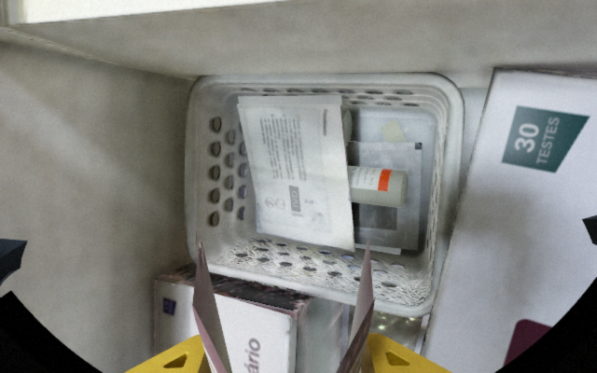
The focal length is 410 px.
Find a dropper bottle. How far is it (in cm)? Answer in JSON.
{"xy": [391, 185], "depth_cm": 24.5}
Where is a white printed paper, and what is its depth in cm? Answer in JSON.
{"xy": [283, 176], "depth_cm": 27.6}
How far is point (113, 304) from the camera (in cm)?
23.3
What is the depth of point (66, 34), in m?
0.15
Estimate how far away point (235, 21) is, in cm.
11.9
